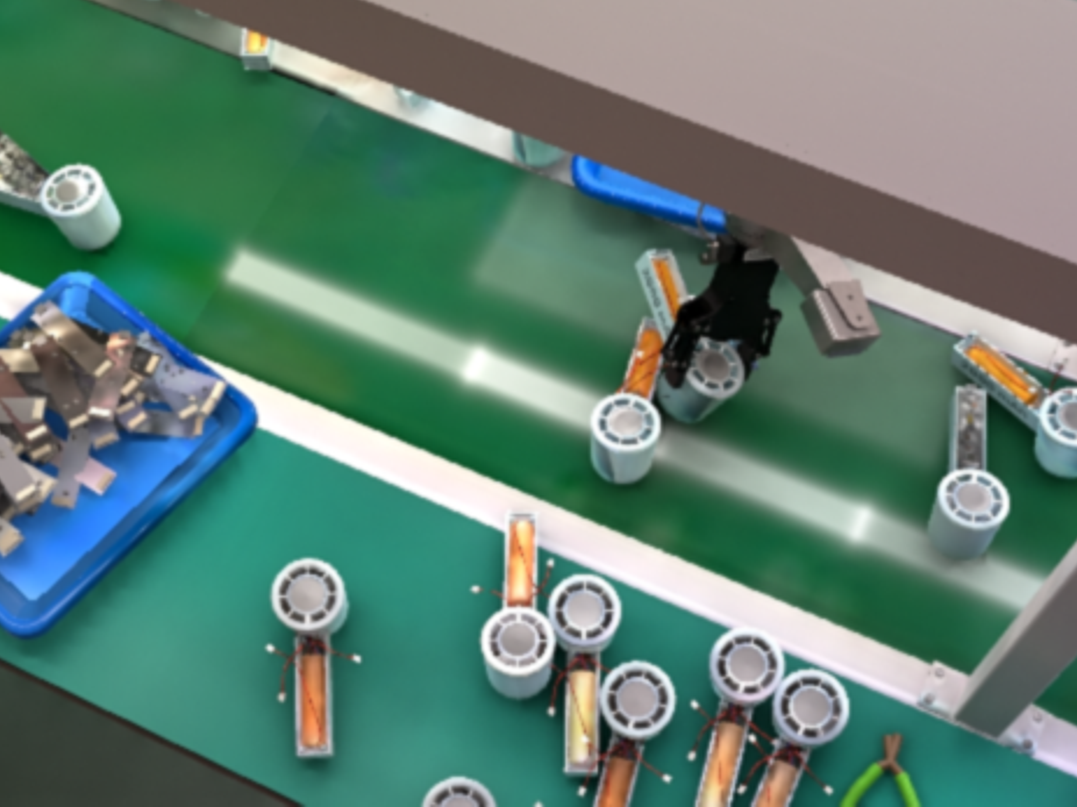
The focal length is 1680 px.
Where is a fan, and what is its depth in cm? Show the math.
Pixel: (973, 496)
Edge pixels: (961, 560), (986, 417)
Apparent size = √((986 - 961)² + (560 - 417)²) = 145 px
Actual size ≈ 12.8 cm
Depth = focal length × actual size / apparent size = 1680 × 12.8 / 145 = 148.3 cm
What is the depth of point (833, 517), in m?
1.433
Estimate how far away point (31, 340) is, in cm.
145.5
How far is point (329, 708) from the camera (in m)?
1.330
